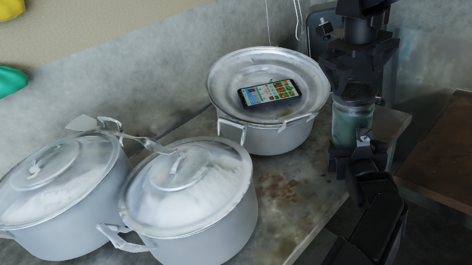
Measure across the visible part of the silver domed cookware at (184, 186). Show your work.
True size ≈ 26.5 cm
Edge pixels: (121, 218), (249, 155)
Size in pixels = √((249 − 121)² + (218 − 155)²) = 143 px
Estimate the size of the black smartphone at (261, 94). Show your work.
True size ≈ 17.0 cm
Edge pixels: (239, 99), (298, 88)
Size in pixels = √((298 − 239)² + (99 − 88)²) = 60 px
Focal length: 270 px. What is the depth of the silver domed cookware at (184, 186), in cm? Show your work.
Distance = focal length × true size / size in pixels = 270 × 26.5 / 143 = 50.0 cm
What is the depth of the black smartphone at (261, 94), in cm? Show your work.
Distance = focal length × true size / size in pixels = 270 × 17.0 / 60 = 76.5 cm
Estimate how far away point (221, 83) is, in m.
0.771
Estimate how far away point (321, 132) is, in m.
0.804
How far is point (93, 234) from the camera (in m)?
0.527
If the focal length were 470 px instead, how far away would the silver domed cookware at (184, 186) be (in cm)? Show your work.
Distance = focal length × true size / size in pixels = 470 × 26.5 / 143 = 87.1 cm
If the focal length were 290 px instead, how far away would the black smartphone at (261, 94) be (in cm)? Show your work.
Distance = focal length × true size / size in pixels = 290 × 17.0 / 60 = 82.2 cm
